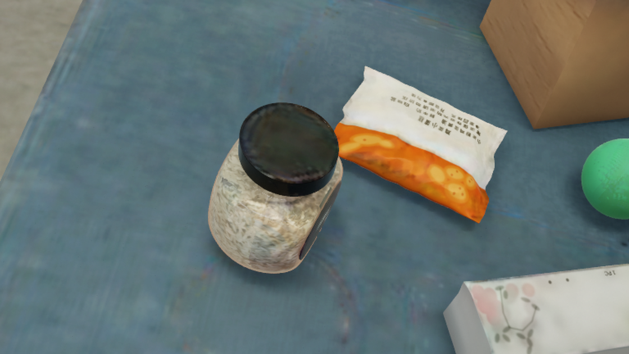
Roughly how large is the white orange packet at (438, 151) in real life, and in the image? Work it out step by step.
True size ≈ 12.8 cm
Endpoints: (343, 107), (491, 176)
Size in pixels = √((491 - 343)² + (176 - 107)²) = 163 px
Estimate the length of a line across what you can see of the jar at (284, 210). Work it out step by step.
True size ≈ 7.9 cm
Endpoints: (210, 198), (326, 218)
Size in pixels = √((326 - 210)² + (218 - 198)²) = 118 px
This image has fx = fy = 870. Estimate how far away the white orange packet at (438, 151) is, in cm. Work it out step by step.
Depth = focal length · true size / size in pixels = 870 · 12.8 / 163 = 68.3 cm
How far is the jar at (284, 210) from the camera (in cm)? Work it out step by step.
Depth = focal length · true size / size in pixels = 870 · 7.9 / 118 = 58.2 cm
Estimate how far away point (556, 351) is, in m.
0.553
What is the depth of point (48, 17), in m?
1.720
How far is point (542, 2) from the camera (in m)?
0.684
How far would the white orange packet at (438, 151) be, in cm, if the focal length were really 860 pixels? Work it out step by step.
Depth = focal length · true size / size in pixels = 860 · 12.8 / 163 = 67.5 cm
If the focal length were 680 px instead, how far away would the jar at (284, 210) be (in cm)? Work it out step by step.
Depth = focal length · true size / size in pixels = 680 · 7.9 / 118 = 45.5 cm
